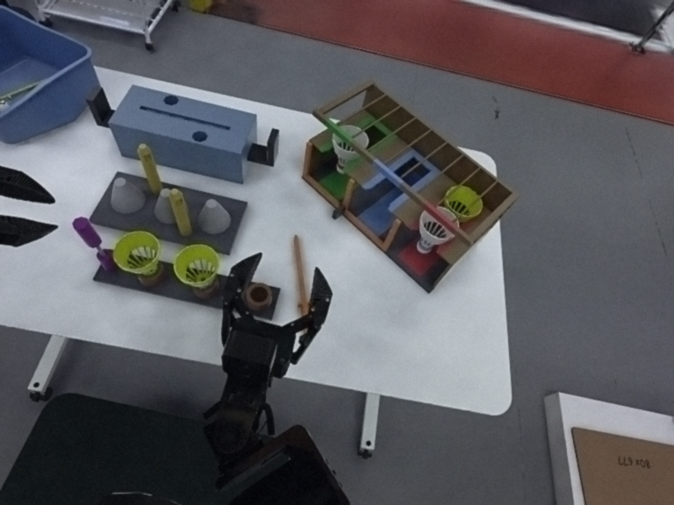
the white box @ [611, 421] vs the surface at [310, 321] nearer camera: surface at [310, 321]
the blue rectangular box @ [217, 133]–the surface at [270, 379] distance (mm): 491
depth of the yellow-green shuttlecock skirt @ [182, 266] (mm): 653
